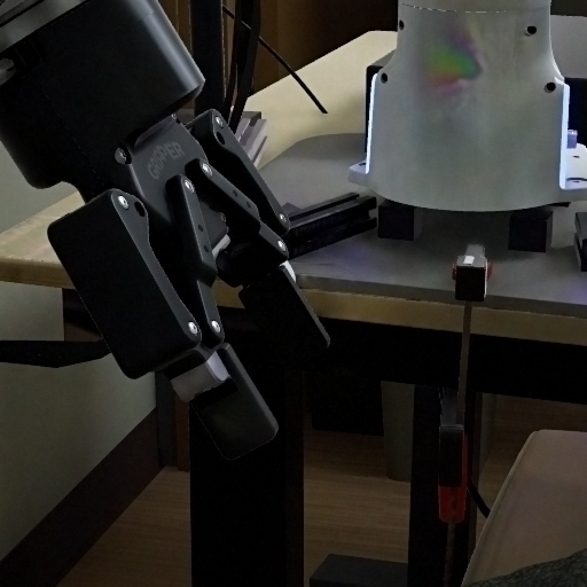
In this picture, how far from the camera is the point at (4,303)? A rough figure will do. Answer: 2.2 metres
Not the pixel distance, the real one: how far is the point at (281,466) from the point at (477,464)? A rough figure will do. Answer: 0.8 metres
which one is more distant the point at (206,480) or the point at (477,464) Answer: the point at (477,464)
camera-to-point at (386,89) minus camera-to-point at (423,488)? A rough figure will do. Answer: -0.8 metres
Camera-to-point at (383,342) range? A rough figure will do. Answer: 1.2 metres
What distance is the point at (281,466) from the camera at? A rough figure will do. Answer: 1.3 metres
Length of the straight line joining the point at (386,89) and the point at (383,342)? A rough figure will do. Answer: 0.2 metres
